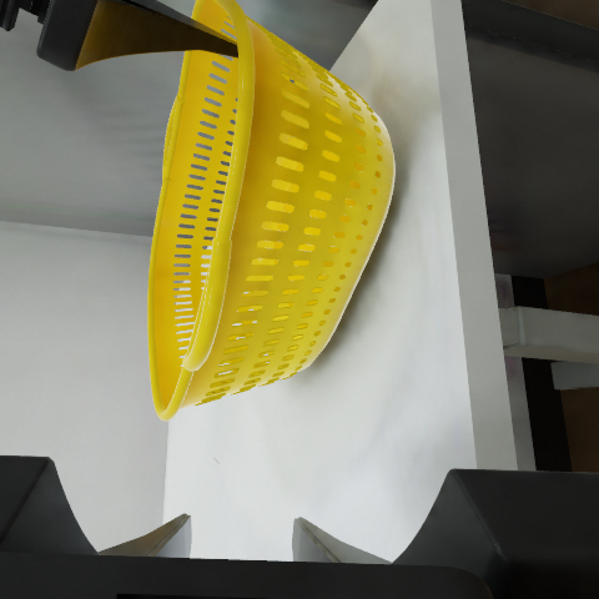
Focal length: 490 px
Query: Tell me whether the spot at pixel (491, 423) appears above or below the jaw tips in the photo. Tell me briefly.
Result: The spot at pixel (491, 423) appears above the jaw tips in the photo.
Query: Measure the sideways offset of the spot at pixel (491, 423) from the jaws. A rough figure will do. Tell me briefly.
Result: 8 cm to the right, more or less.
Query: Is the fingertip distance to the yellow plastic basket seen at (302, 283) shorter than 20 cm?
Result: Yes.
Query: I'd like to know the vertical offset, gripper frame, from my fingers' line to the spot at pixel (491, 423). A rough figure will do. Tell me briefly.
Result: Approximately 2 cm up.
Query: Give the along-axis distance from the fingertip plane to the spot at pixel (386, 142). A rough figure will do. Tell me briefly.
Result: Something like 11 cm.
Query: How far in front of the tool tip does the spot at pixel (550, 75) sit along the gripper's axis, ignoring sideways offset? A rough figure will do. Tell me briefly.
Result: Around 35 cm to go.
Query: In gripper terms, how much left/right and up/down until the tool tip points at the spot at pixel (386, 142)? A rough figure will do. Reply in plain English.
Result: 6 cm to the right and 10 cm up in the gripper's frame.
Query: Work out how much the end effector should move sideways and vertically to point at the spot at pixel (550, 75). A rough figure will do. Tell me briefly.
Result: Slide 25 cm to the right and 12 cm up.
